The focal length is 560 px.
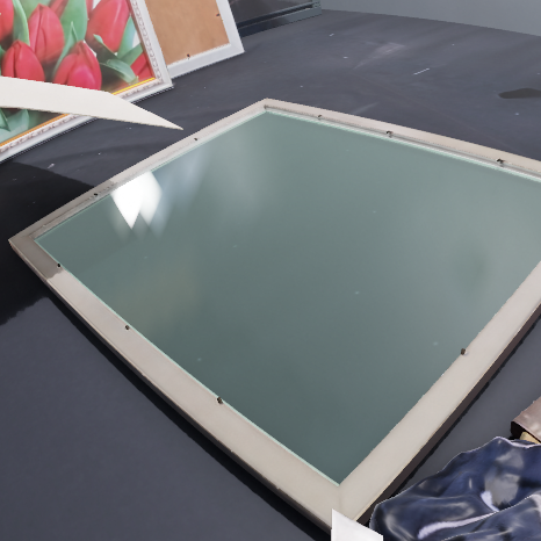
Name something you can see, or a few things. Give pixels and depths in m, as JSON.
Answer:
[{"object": "white paper sheet", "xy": [37, 95], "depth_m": 0.440}]

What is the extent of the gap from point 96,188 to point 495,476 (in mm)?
521

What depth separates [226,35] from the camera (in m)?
1.01

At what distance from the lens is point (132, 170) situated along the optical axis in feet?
2.09

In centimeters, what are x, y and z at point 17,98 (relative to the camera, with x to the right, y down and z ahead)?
(-20.6, -13.5, 40.6)

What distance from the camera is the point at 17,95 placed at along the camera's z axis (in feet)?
1.36

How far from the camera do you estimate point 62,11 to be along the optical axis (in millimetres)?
825

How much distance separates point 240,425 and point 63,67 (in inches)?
29.73

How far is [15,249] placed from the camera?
554 mm

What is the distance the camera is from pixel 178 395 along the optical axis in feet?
1.12

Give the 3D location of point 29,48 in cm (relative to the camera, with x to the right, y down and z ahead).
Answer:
(-40.4, -35.6, 81.6)

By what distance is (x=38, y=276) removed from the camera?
20.19 inches

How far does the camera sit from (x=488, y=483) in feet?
0.79
